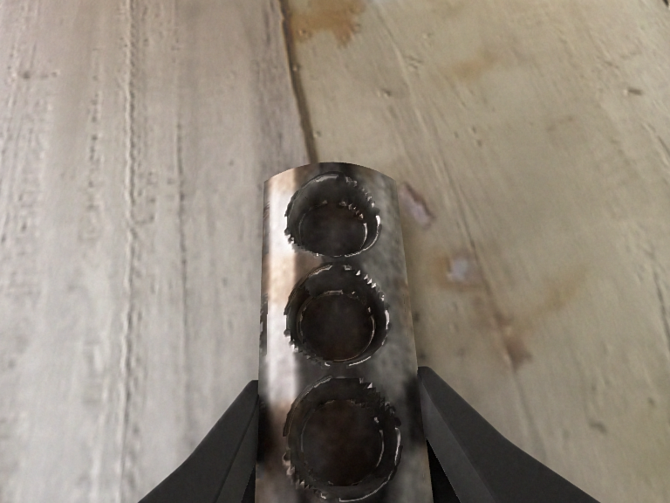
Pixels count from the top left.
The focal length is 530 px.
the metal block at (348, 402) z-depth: 10.3 centimetres
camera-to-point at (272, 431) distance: 9.7 centimetres
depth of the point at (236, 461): 8.1 centimetres
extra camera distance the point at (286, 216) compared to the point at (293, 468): 2.5 centimetres
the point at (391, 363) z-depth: 10.2 centimetres
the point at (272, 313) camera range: 10.9 centimetres
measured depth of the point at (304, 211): 12.3 centimetres
